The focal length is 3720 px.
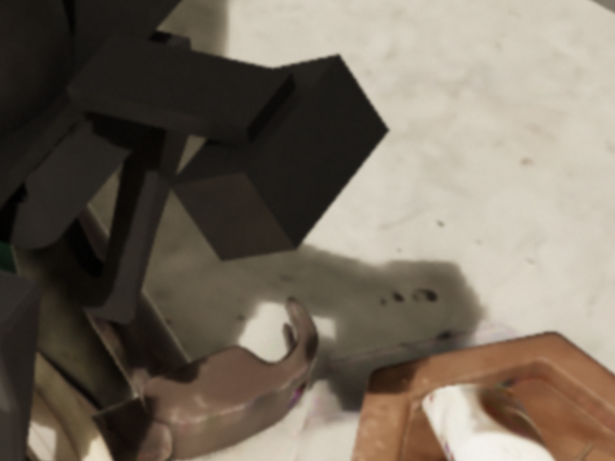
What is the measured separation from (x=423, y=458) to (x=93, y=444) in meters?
0.110

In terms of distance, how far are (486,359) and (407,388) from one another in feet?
0.084

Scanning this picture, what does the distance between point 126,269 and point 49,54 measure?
98mm

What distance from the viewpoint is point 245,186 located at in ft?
2.645

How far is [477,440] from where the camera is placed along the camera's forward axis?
1029 mm

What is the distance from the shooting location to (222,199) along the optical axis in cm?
81.4

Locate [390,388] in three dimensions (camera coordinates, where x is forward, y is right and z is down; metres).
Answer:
(1.049, 0.023, 0.045)

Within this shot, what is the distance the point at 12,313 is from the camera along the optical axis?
847 millimetres

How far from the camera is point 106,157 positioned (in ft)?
2.871

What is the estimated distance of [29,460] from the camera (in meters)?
1.006

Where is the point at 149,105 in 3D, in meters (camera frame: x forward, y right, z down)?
(0.824, -0.035, -0.028)

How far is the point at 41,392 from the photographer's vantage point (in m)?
0.991

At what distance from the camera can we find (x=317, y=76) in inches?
32.47

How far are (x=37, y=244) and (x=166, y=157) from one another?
0.056 meters

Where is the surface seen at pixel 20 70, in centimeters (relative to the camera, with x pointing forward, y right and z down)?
(84.3, -6.5, -3.6)

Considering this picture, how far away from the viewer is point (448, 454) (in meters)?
1.033
